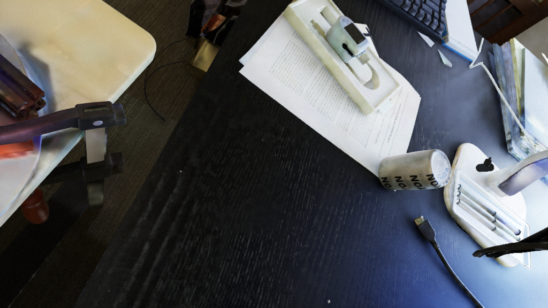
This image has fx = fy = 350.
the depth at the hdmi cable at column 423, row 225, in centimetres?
49.2 cm
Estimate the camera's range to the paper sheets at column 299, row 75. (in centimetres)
50.4 cm
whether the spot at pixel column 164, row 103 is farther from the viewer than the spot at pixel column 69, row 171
yes
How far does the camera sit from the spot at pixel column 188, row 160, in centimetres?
37.6 cm
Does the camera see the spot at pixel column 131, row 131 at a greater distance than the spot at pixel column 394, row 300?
yes
